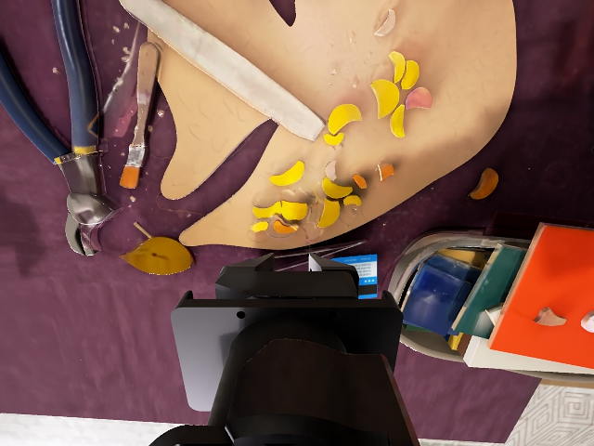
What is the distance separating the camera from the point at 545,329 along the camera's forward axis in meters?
0.230

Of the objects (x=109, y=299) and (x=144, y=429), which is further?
(x=144, y=429)

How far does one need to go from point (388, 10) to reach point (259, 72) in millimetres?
107

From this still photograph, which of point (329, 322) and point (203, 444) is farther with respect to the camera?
point (329, 322)

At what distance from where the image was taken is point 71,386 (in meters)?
0.349

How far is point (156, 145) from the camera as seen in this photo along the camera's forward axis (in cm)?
24.2

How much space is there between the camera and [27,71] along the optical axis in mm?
221

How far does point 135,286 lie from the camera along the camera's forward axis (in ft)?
0.968

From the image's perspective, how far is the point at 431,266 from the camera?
0.803 feet

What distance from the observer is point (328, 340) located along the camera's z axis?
0.111 meters

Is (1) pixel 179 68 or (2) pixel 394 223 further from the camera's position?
(2) pixel 394 223

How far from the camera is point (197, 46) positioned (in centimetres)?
20.6

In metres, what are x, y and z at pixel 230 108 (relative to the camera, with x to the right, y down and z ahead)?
(-0.056, -0.097, 0.225)

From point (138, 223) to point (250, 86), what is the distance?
17.1 centimetres

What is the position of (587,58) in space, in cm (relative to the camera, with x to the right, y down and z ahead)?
(23.8, -13.5, 21.9)

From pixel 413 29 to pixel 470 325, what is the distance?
253mm

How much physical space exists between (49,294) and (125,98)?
23.7cm
